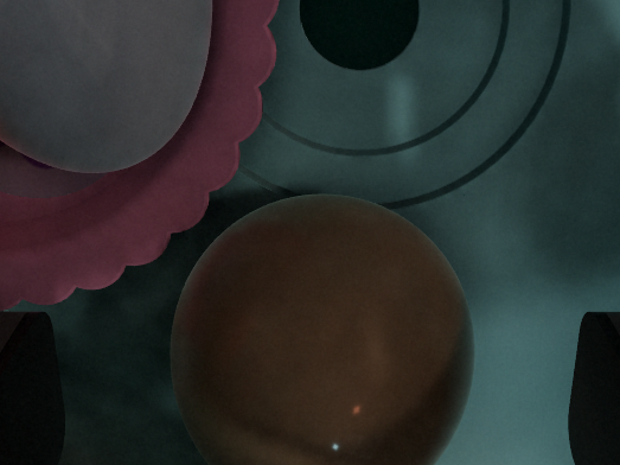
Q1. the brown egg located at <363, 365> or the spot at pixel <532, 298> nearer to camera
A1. The brown egg located at <363, 365> sits closer.

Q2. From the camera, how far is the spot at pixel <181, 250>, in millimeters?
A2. Its depth is about 139 millimeters.

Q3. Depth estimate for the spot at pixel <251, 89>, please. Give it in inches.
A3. The camera is 4.8 inches from the spot at pixel <251, 89>.

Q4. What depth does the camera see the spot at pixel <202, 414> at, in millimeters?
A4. 108 millimeters from the camera.

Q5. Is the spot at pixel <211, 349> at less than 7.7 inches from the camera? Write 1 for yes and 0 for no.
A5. 1

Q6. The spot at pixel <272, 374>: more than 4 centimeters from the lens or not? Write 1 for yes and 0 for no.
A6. 1

